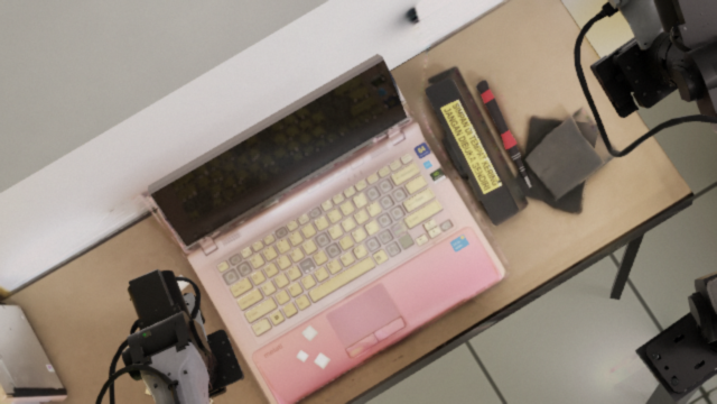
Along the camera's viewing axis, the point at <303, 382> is 1.9 m out.
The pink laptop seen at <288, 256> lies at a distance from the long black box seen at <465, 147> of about 0.3 m.
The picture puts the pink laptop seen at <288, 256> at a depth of 1.9 m.
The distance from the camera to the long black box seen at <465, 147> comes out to 1.9 m.
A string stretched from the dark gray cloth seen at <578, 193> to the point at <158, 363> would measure 0.6 m.
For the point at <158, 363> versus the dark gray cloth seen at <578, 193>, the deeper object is the dark gray cloth seen at <578, 193>.
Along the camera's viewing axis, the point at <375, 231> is 1.9 m out.
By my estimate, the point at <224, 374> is 1.8 m from the camera.
